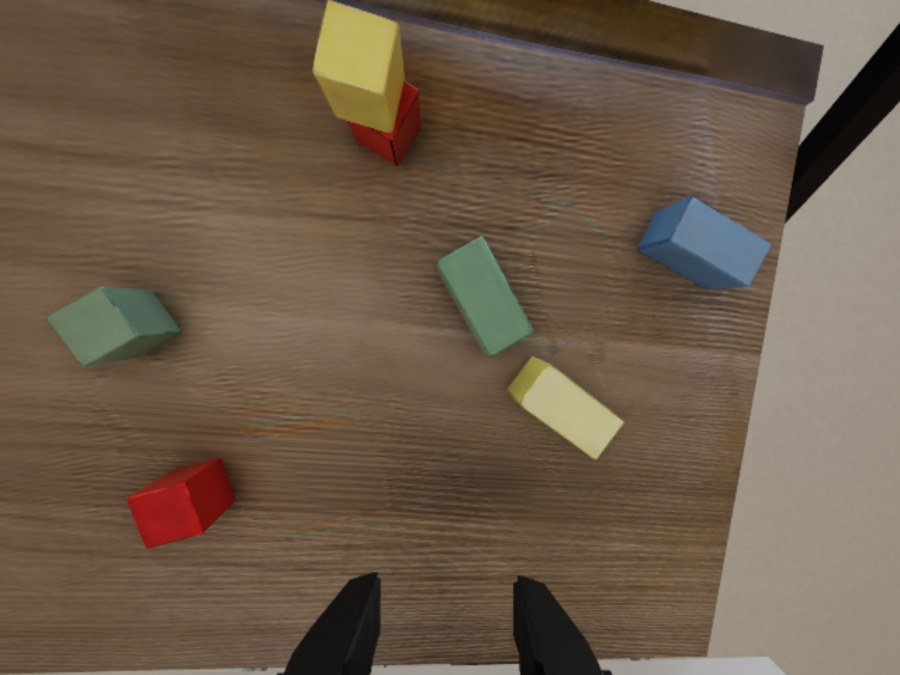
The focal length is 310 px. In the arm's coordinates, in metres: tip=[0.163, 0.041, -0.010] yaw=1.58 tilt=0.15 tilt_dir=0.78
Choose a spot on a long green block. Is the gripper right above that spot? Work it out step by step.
Long green block: at (490, 325)
Going straight down, the gripper lands at: (438, 483)
Gap right in the picture: about 0.028 m
Gap up in the picture: about 0.106 m
Picture right, in the arm's axes = (cos(yaw), sin(yaw)) = (cos(1.58), sin(1.58)) = (-0.009, 1.000)
Picture up, in the arm's axes = (-sin(yaw), cos(yaw)) = (-1.000, -0.009)
Move = gap right * picture right + gap up * picture up = 0.028 * (-0.009, 1.000) + 0.106 * (-1.000, -0.009) = (-0.106, 0.027) m
New position = tip + move = (0.163, 0.041) + (-0.106, 0.027) = (0.057, 0.068) m
Distance to move = sqrt((-0.106)^2 + 0.027^2) = 0.109 m
Lined up (within 0.02 m)? 0.109 >= 0.02, so no
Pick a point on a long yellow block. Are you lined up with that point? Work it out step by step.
Long yellow block: at (594, 433)
Going straight down, the gripper lands at: (438, 483)
Gap right in the picture: about 0.090 m
Gap up in the picture: about 0.042 m
Picture right, in the arm's axes = (cos(yaw), sin(yaw)) = (cos(1.58), sin(1.58)) = (-0.009, 1.000)
Picture up, in the arm's axes = (-sin(yaw), cos(yaw)) = (-1.000, -0.009)
Move = gap right * picture right + gap up * picture up = 0.090 * (-0.009, 1.000) + 0.042 * (-1.000, -0.009) = (-0.043, 0.090) m
New position = tip + move = (0.163, 0.041) + (-0.043, 0.090) = (0.120, 0.131) m
Distance to move = sqrt((-0.043)^2 + 0.090^2) = 0.100 m
Lined up (within 0.02 m)? 0.100 >= 0.02, so no
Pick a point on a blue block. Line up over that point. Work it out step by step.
Blue block: at (712, 263)
Going straight down, the gripper lands at: (438, 483)
Gap right in the picture: about 0.159 m
Gap up in the picture: about 0.142 m
Picture right, in the arm's axes = (cos(yaw), sin(yaw)) = (cos(1.58), sin(1.58)) = (-0.009, 1.000)
Picture up, in the arm's axes = (-sin(yaw), cos(yaw)) = (-1.000, -0.009)
Move = gap right * picture right + gap up * picture up = 0.159 * (-0.009, 1.000) + 0.142 * (-1.000, -0.009) = (-0.143, 0.158) m
New position = tip + move = (0.163, 0.041) + (-0.143, 0.158) = (0.020, 0.199) m
Distance to move = sqrt((-0.143)^2 + 0.158^2) = 0.213 m
Lined up before moving (within 0.02 m)? 0.213 >= 0.02, so no
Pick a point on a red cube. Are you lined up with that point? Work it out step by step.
Red cube: at (398, 148)
Going straight down, the gripper lands at: (438, 483)
Gap right in the picture: about -0.021 m
Gap up in the picture: about 0.202 m
Picture right, in the arm's axes = (cos(yaw), sin(yaw)) = (cos(1.58), sin(1.58)) = (-0.009, 1.000)
Picture up, in the arm's axes = (-sin(yaw), cos(yaw)) = (-1.000, -0.009)
Move = gap right * picture right + gap up * picture up = -0.021 * (-0.009, 1.000) + 0.202 * (-1.000, -0.009) = (-0.202, -0.023) m
New position = tip + move = (0.163, 0.041) + (-0.202, -0.023) = (-0.039, 0.018) m
Distance to move = sqrt((-0.202)^2 + (-0.023)^2) = 0.203 m
Lined up (within 0.02 m)? 0.203 >= 0.02, so no
